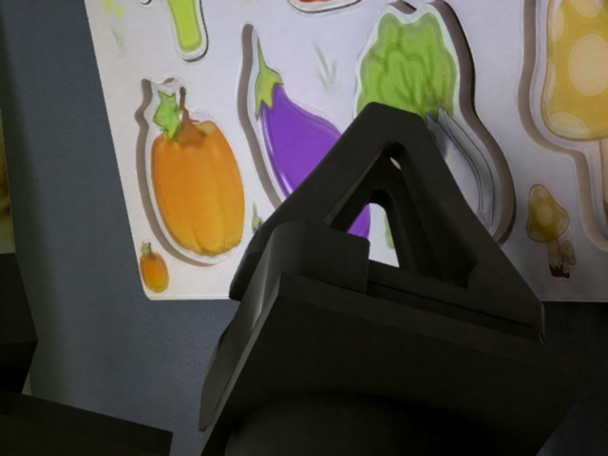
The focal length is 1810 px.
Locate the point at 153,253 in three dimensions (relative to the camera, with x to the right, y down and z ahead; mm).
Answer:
(-52, 9, 618)

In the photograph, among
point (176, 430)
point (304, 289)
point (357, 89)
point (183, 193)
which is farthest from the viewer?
point (176, 430)

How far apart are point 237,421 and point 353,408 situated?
0.029 metres

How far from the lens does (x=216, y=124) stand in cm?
56.9

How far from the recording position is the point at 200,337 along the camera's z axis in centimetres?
62.1

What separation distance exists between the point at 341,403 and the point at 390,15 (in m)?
0.130

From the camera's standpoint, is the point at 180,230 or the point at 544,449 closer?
the point at 544,449

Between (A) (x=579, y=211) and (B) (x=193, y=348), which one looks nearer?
(A) (x=579, y=211)

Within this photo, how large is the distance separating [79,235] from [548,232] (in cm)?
30.6

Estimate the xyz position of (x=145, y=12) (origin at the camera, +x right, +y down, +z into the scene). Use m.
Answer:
(-0.051, -0.070, 0.586)

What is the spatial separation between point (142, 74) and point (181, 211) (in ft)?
0.155

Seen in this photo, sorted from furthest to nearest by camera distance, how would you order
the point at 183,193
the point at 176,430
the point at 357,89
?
the point at 176,430
the point at 183,193
the point at 357,89

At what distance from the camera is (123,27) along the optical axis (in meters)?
0.602

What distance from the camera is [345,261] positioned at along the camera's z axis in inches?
14.50

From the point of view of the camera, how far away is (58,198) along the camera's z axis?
70.6 cm

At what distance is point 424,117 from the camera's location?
45.7 centimetres

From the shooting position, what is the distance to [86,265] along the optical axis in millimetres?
695

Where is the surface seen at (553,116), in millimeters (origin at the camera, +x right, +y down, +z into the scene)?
(58, -26, 421)

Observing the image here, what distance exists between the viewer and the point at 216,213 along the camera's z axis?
0.582 m

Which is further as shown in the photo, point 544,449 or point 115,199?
point 115,199

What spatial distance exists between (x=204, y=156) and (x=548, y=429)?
0.234 meters

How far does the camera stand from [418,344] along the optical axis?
35.3cm

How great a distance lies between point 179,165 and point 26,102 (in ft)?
0.457
